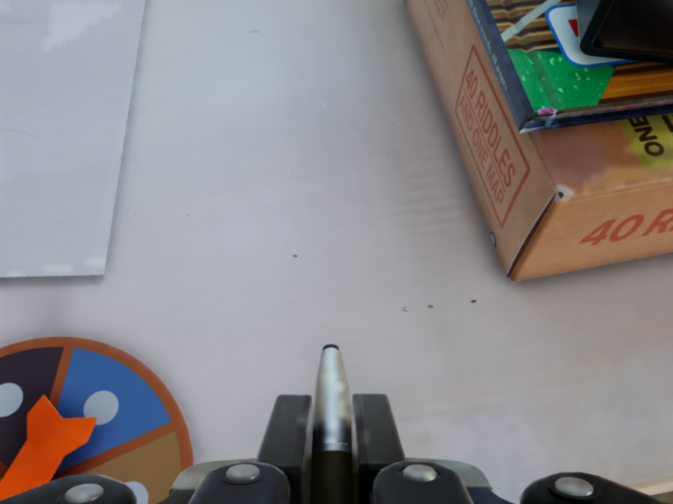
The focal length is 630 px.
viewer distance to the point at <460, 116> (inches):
9.7
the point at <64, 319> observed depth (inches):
8.6
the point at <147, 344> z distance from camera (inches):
8.4
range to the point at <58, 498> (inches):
3.0
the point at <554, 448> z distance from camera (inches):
7.9
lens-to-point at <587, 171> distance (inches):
7.4
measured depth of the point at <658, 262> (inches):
9.2
